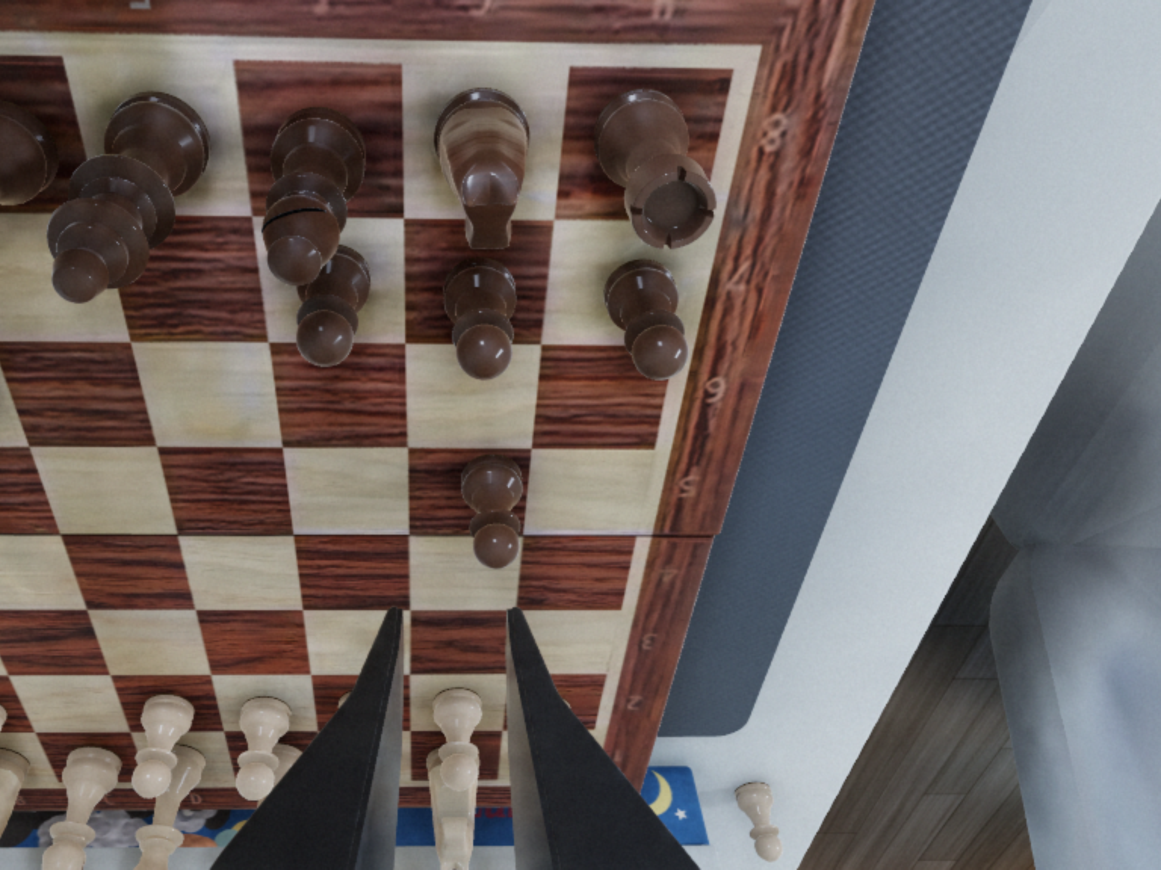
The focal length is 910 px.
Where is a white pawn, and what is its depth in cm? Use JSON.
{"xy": [259, 710], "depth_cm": 28.1}
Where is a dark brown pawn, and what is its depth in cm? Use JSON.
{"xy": [496, 529], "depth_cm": 20.7}
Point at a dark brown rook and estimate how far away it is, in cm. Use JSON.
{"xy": [632, 129], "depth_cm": 16.2}
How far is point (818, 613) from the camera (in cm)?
31.1
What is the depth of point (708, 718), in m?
0.346
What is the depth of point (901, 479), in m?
0.273
